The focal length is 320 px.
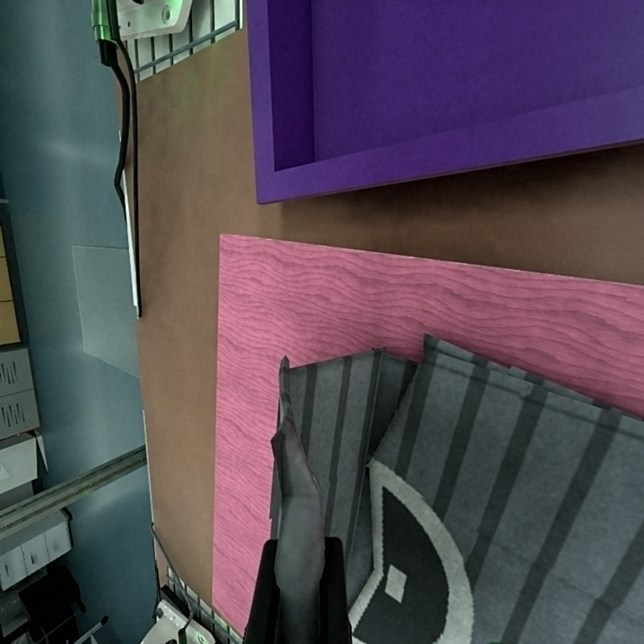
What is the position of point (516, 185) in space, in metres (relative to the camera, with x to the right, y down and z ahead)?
(0.133, -0.094, 0.222)

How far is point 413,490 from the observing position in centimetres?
19.3

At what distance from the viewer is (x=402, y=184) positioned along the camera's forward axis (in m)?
0.264

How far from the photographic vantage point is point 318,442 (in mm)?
177

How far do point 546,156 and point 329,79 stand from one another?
8.02 inches

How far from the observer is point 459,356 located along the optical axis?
6.66 inches

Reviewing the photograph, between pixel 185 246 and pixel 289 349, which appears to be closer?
pixel 289 349

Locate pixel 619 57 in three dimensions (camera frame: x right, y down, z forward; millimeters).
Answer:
(168, -149, 182)

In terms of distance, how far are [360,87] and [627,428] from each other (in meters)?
0.288

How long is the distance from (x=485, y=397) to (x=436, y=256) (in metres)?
0.133

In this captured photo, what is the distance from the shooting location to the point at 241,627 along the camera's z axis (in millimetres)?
350

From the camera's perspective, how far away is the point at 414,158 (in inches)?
7.77

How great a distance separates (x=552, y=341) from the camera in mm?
153

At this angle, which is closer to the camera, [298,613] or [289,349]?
[298,613]

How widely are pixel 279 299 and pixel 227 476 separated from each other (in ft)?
0.644

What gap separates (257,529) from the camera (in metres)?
0.307

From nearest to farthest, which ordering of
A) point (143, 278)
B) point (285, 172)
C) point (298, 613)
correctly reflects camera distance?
1. point (298, 613)
2. point (285, 172)
3. point (143, 278)
